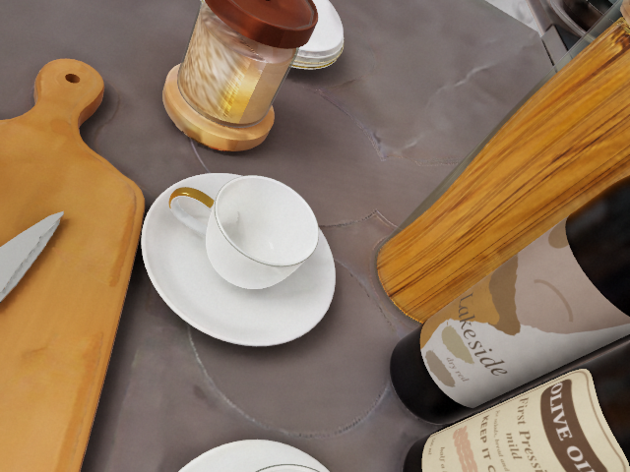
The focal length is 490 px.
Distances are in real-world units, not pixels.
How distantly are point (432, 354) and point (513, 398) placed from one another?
68mm

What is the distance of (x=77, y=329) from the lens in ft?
0.918

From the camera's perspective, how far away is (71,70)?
389mm

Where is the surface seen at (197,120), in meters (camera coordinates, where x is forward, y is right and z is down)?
(0.414, -0.099, -0.097)

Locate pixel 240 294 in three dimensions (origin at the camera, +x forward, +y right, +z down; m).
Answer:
(0.355, -0.053, 0.042)

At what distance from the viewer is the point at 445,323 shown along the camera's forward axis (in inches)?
13.14

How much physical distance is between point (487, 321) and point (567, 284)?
2.22 inches

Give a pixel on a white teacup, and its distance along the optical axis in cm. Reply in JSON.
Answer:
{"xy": [258, 211], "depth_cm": 37.2}

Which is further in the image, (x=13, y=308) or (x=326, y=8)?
(x=326, y=8)

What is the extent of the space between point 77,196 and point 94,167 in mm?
29

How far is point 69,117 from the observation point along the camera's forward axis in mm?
362

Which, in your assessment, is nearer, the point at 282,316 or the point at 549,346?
the point at 549,346

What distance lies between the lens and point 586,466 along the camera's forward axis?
22.6 centimetres

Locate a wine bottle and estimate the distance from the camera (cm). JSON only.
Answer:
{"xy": [497, 340], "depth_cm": 29.5}

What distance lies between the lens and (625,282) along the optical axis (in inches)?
9.28

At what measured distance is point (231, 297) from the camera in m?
0.351

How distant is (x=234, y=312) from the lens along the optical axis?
343 millimetres

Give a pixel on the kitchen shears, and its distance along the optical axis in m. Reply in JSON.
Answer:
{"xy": [28, 244], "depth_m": 0.287}

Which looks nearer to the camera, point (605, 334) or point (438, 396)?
point (605, 334)

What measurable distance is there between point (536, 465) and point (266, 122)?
339mm
